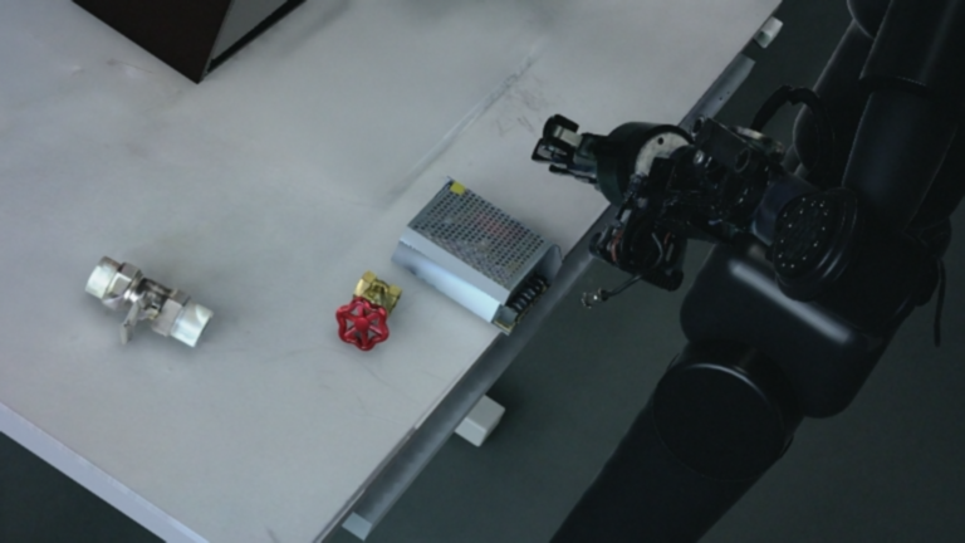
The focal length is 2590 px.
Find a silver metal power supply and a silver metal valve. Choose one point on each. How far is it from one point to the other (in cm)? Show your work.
Silver metal power supply: pixel (519, 258), depth ≈ 222.9 cm
Silver metal valve: pixel (174, 303), depth ≈ 202.8 cm
Offset across the image ≈ 27.6 cm
Depth offset = 222.9 − 202.8 = 20.1 cm
Straight-line distance = √(offset across the image² + depth offset²) = √(27.6² + 20.1²) = 34.1 cm
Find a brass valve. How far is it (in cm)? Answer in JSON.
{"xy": [385, 299], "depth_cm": 215.4}
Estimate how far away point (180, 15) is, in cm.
228.0
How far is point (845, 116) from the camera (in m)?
2.145
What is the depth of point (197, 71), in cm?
229.9
